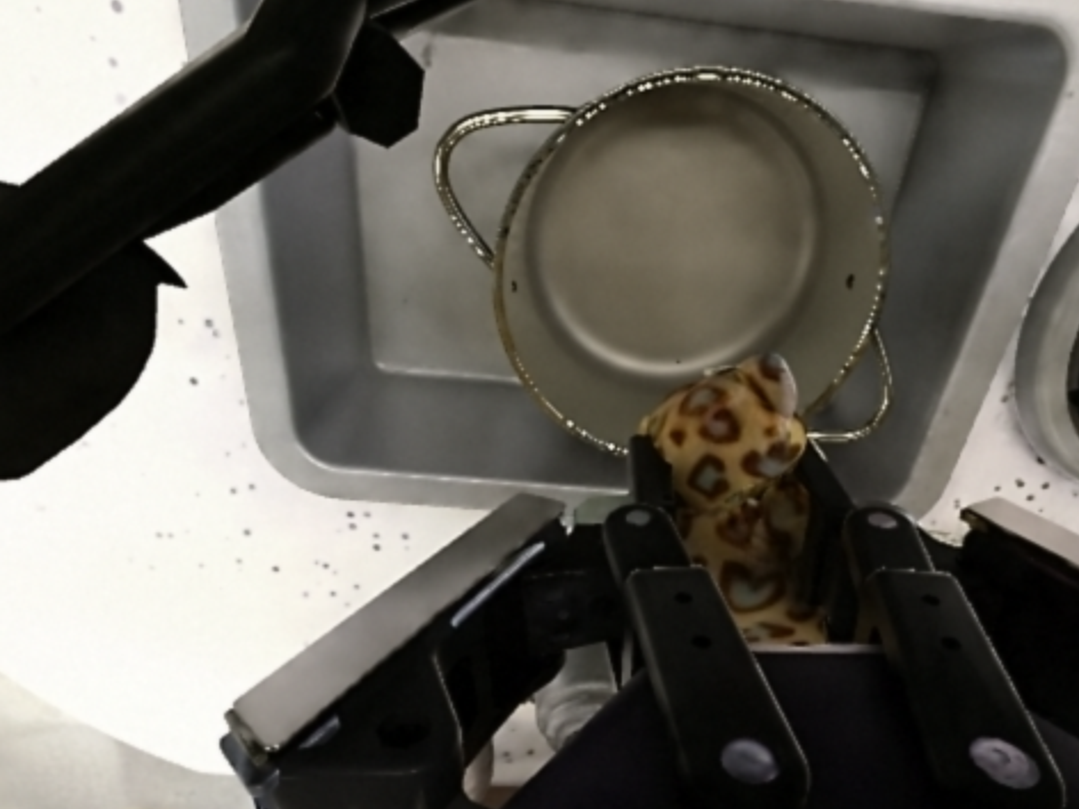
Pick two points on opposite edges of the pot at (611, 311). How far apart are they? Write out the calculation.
Actual size ~ 12.9 cm
Opposite edges: (491, 273), (891, 245)
Size in the image = sqrt((891 - 491)**2 + (273 - 245)**2) = 401 px
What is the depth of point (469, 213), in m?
0.282
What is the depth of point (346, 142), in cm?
26.3
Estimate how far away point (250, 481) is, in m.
0.268
